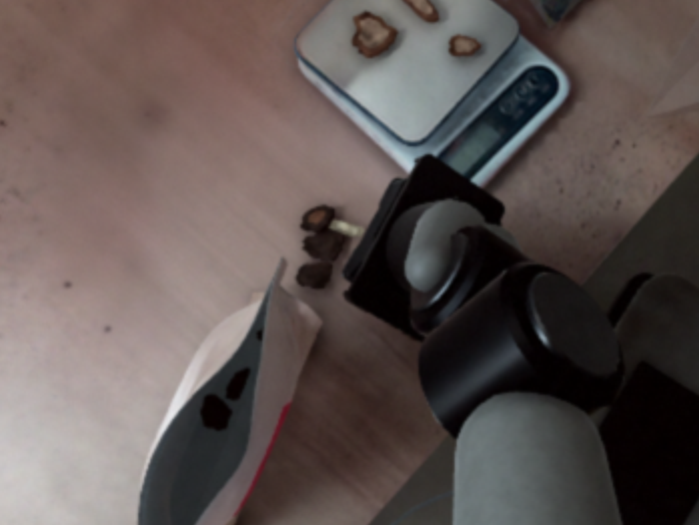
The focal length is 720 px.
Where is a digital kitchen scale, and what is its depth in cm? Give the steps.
Pixel: (437, 99)
Edge pixels: (368, 134), (494, 2)
Span in pixels = sqrt((494 - 368)^2 + (134 - 2)^2) = 182 px
Real span: about 13.5 cm
Depth = focal length * real span / span in pixels = 720 * 13.5 / 182 = 53.4 cm
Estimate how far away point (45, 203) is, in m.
0.554
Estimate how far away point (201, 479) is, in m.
0.478
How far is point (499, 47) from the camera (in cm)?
53.1
